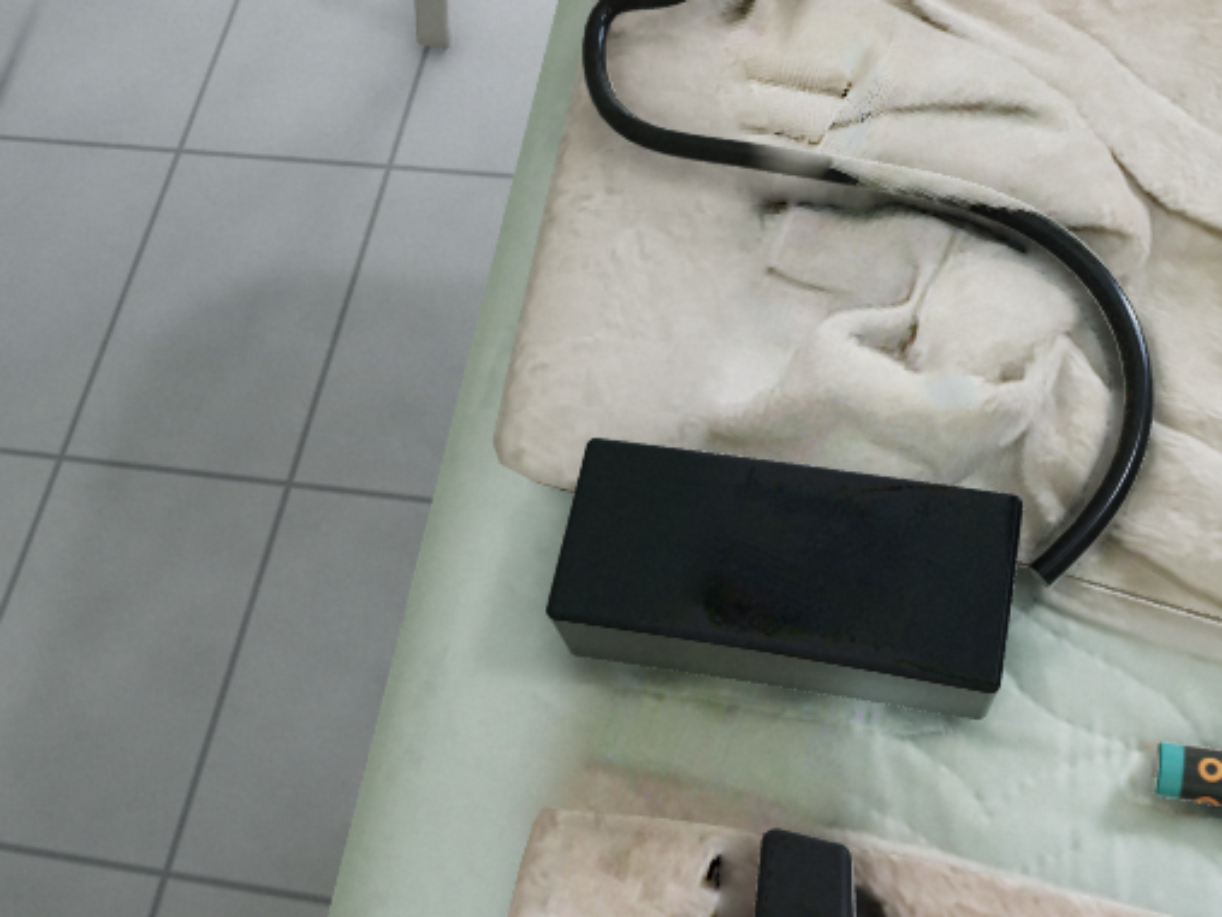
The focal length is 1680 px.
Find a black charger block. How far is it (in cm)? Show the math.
Position in the image: (917, 590)
Edges: (561, 544), (1009, 609)
Apparent size = √((1009 - 561)² + (609 - 544)²) = 453 px
True size ≈ 12.0 cm
Distance from the camera = focal length · true size / apparent size = 1680 · 12.0 / 453 = 44.5 cm
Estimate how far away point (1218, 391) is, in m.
0.483
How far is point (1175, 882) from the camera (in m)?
0.430
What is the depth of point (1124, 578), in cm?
46.4
